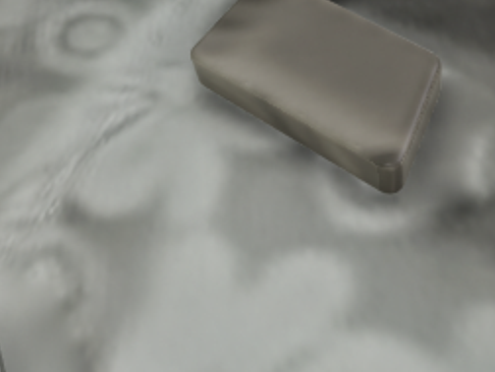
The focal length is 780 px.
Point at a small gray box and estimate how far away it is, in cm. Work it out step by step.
Position in the image: (350, 83)
Edge pixels: (287, 135), (356, 14)
Size in the image = sqrt((356 - 287)**2 + (135 - 14)**2) = 139 px
Physical size ~ 3.9 cm
Distance = focal length * physical size / size in the image = 780 * 3.9 / 139 = 21.9 cm
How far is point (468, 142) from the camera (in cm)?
19.9
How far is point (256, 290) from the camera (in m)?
0.188
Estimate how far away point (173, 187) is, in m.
0.213
